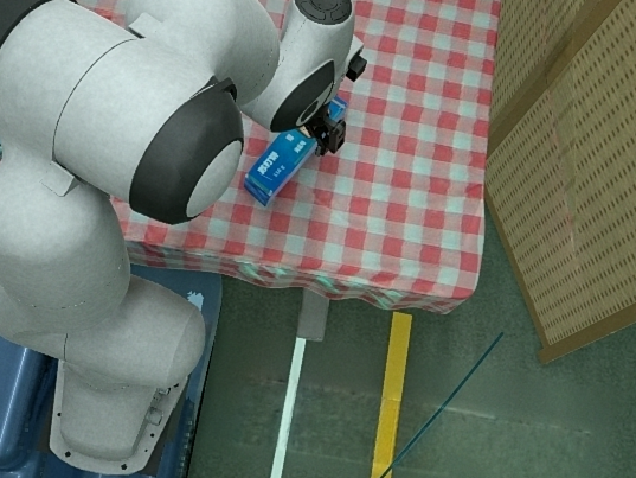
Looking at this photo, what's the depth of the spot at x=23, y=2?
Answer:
0.566 m
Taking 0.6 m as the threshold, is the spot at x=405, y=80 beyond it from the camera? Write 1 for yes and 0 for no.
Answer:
1
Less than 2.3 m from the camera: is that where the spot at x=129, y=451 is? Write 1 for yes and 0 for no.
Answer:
1
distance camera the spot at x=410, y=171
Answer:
1.333 m
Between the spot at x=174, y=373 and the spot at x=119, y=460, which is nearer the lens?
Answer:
The spot at x=174, y=373
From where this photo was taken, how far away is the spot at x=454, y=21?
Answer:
1.437 m
